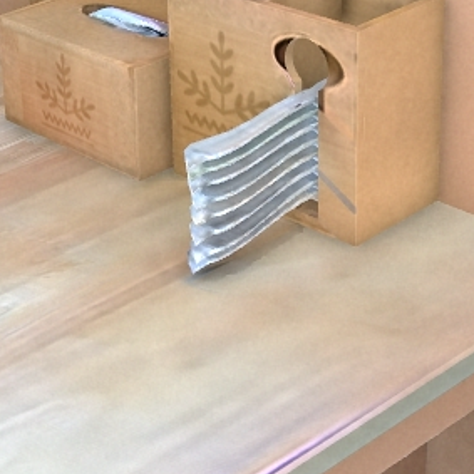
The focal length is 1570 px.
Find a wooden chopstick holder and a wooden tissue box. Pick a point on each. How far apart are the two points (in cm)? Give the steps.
Wooden chopstick holder: at (401, 67), depth ≈ 98.7 cm
Wooden tissue box: at (67, 76), depth ≈ 113.2 cm
Gap in the image plane ≈ 21.5 cm
Depth gap = 113.2 - 98.7 = 14.5 cm
Total distance = √(gap in the image plane² + depth gap²) = √(21.5² + 14.5²) = 25.9 cm
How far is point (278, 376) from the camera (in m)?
0.871
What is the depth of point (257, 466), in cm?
79.7
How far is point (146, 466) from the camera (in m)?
0.801
